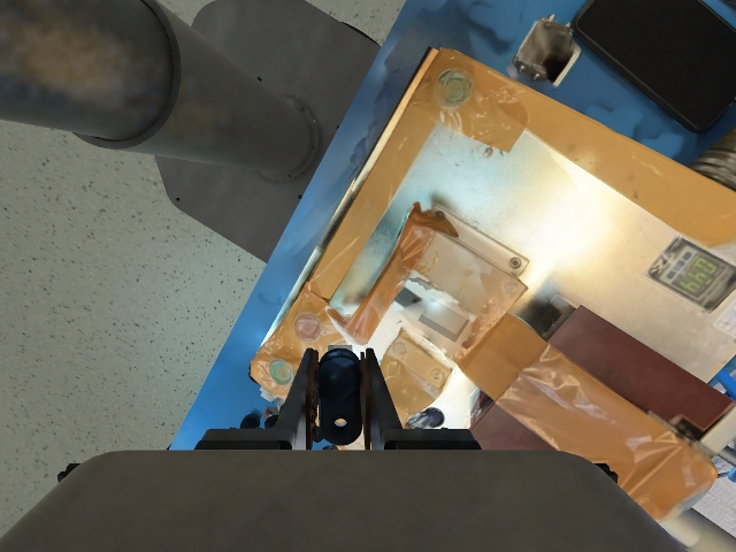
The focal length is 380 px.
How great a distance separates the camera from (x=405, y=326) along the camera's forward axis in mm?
264

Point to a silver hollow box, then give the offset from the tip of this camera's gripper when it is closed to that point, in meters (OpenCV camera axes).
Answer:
[551, 44], offset (0.193, -0.277, 0.192)

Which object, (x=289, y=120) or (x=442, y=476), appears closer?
(x=442, y=476)

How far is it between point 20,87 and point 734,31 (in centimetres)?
58.2

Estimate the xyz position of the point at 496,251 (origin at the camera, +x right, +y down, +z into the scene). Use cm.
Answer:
(9.4, -1.9, 29.5)

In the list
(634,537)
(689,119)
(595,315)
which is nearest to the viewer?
(634,537)

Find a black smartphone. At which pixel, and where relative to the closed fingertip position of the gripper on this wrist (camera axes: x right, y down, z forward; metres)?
(700, 82), offset (0.325, -0.232, 0.185)

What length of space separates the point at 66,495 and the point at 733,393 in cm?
39.6

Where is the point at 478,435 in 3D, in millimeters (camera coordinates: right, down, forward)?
(68, 99, 244)

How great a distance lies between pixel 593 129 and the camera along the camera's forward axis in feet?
0.910

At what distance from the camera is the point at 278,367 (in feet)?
1.133

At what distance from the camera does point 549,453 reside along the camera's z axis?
0.335 ft

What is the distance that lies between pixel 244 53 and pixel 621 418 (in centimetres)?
99.0

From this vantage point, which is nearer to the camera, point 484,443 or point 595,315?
point 595,315

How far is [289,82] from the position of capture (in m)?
0.889

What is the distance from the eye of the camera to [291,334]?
352mm

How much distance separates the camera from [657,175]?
272 mm

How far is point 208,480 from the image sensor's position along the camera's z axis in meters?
0.086

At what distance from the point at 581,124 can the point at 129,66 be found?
1.152ft
